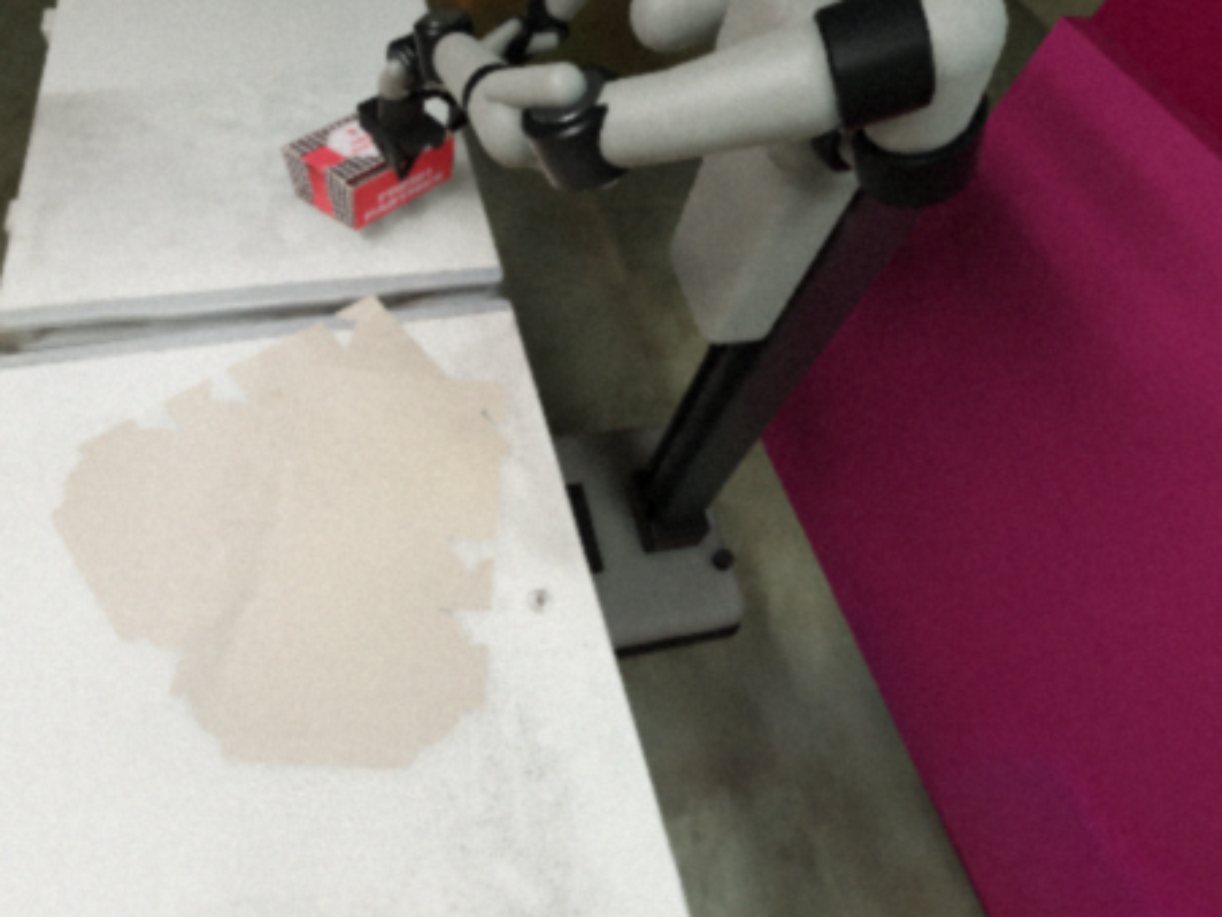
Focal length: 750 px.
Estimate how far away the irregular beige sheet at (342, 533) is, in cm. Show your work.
Physical size ≈ 43.1 cm
Edges: (321, 765), (357, 370)
Size in pixels = √((357 − 321)² + (765 − 370)²) = 397 px
Distance from the camera = focal length × physical size ÷ size in pixels = 750 × 43.1 ÷ 397 = 81.4 cm
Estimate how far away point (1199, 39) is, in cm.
94.2
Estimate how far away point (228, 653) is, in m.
0.73
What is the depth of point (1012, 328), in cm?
121.1
